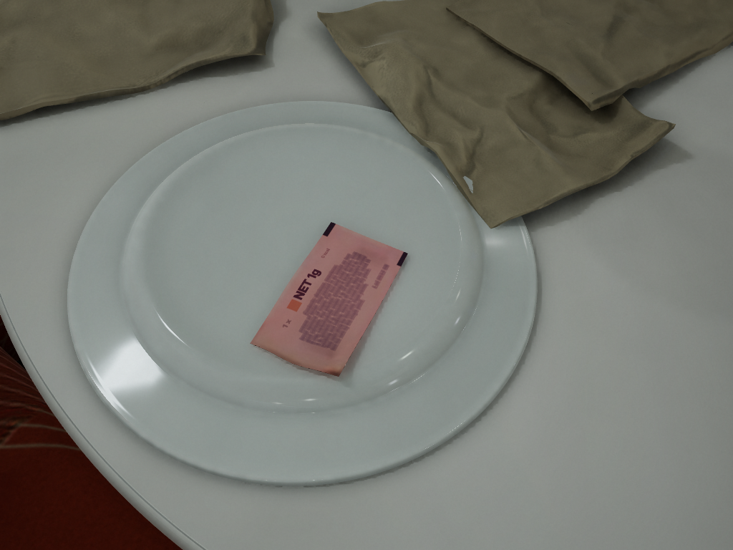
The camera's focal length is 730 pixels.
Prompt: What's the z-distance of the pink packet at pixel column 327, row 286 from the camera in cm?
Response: 27.4 centimeters

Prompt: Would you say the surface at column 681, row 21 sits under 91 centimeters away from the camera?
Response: yes

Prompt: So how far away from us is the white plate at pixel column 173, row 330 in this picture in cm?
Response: 26.6 centimeters

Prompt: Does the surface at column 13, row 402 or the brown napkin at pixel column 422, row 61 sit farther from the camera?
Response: the surface at column 13, row 402

